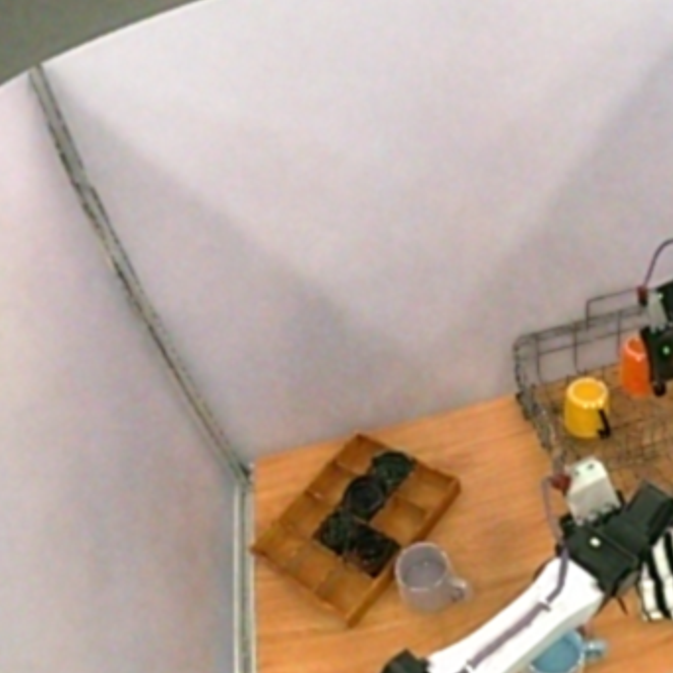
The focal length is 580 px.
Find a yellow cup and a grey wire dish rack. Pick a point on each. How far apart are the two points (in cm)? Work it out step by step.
Yellow cup: at (579, 398), depth ≈ 105.1 cm
Grey wire dish rack: at (526, 396), depth ≈ 114.7 cm
Offset in the image plane ≈ 8.2 cm
Depth offset = 114.7 - 105.1 = 9.6 cm
Total distance = √(offset in the image plane² + depth offset²) = √(8.2² + 9.6²) = 12.6 cm
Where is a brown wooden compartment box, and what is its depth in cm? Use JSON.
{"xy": [300, 569], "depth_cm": 102.3}
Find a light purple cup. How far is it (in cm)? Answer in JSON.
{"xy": [420, 581], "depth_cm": 95.6}
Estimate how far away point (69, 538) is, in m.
0.605
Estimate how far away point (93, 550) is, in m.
0.648
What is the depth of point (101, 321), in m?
0.841
